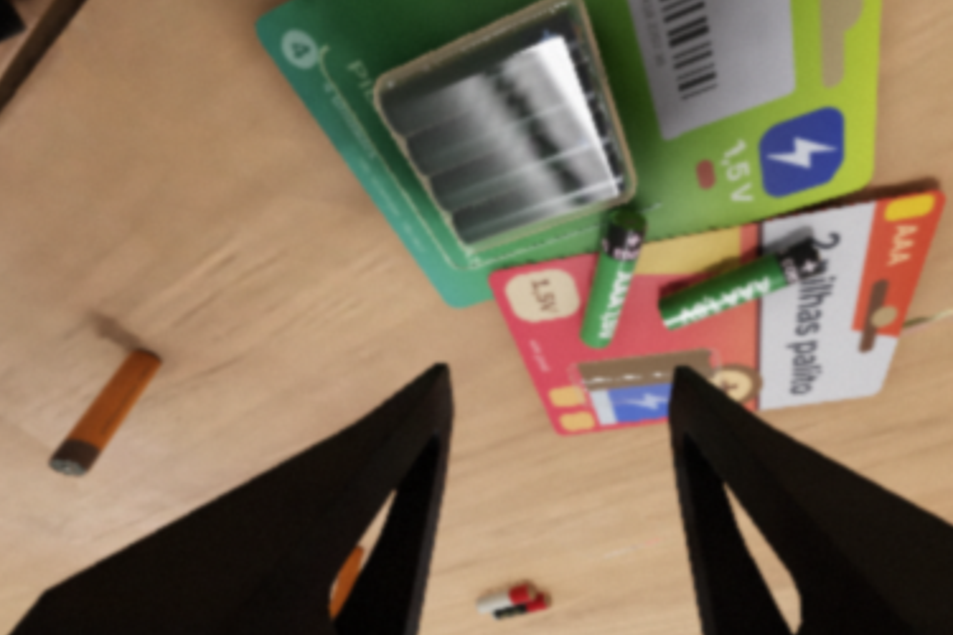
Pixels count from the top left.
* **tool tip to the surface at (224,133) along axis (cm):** 4.2
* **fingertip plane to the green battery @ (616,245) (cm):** 3.3
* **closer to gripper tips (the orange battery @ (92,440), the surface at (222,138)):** surface at (222,138)
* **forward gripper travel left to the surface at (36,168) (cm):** 4.4
